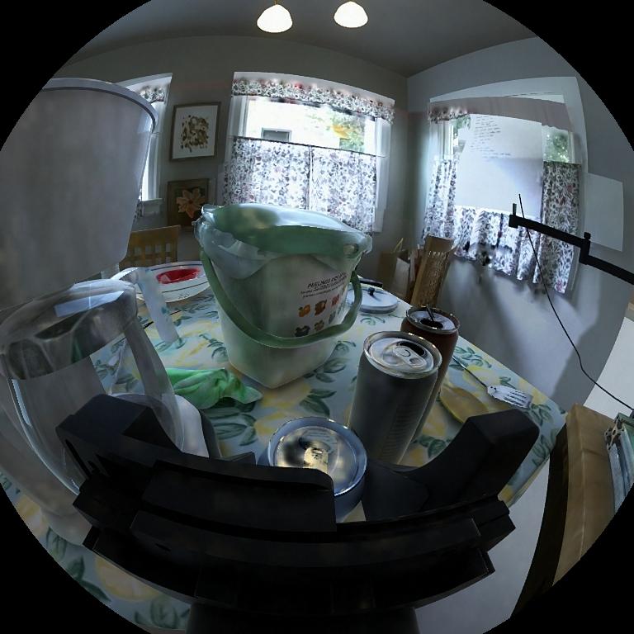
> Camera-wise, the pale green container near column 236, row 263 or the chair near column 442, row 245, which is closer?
the pale green container
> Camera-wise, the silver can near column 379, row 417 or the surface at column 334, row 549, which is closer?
the surface at column 334, row 549
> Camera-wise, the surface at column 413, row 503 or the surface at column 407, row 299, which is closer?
the surface at column 413, row 503
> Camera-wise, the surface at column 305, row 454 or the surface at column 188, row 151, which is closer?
the surface at column 305, row 454
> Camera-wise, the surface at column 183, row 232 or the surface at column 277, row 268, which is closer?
the surface at column 277, row 268
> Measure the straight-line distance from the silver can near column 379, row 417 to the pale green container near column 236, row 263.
186 mm
